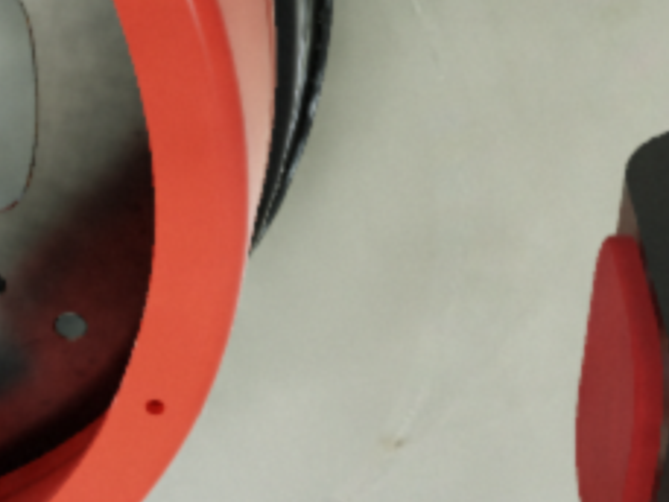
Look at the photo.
Relative to the camera, the point at <51, 86> sits at a depth of 228 millimeters.
The z-distance from the camera to the point at <232, 112> is 185 millimeters.
Seen from the camera, the point at <647, 322> lies at a depth of 137 millimeters.
The image puts the point at <153, 477> at a depth of 221 millimeters.
The depth of the point at <59, 304> is 253 millimeters.
The vector from the point at <585, 497> to the point at <647, 322> has a length of 31 millimeters.
